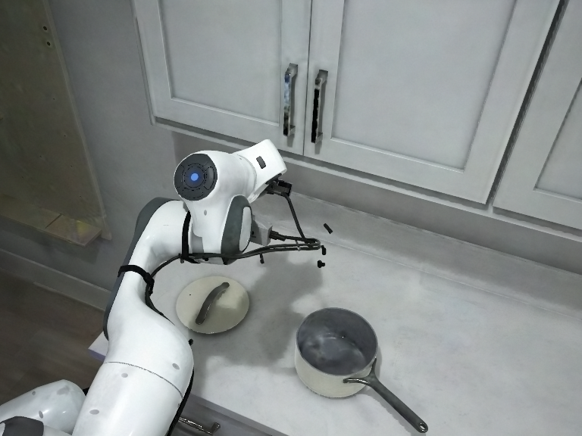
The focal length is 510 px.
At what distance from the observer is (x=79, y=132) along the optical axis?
5.977 ft

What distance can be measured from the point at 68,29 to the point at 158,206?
41.81 inches

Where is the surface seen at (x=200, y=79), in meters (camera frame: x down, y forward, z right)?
(-0.297, 1.094, -0.193)

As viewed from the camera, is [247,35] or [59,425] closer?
[59,425]

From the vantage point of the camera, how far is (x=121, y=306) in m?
0.694

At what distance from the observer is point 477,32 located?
2.682 ft

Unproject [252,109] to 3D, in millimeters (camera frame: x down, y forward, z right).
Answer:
(-231, 1087, -81)

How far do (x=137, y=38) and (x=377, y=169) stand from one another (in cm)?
58.6

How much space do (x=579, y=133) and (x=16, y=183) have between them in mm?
2134

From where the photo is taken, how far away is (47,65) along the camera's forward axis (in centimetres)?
168.2

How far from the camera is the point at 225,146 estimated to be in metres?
1.611

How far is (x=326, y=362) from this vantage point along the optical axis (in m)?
1.318

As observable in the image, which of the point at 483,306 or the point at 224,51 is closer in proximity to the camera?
the point at 224,51

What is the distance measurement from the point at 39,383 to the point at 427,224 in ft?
6.100

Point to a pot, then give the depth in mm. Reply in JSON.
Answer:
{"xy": [348, 353], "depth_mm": 1340}

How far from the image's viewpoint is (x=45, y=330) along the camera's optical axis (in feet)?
8.181

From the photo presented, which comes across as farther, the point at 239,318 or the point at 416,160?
the point at 239,318

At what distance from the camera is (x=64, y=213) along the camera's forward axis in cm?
218.6
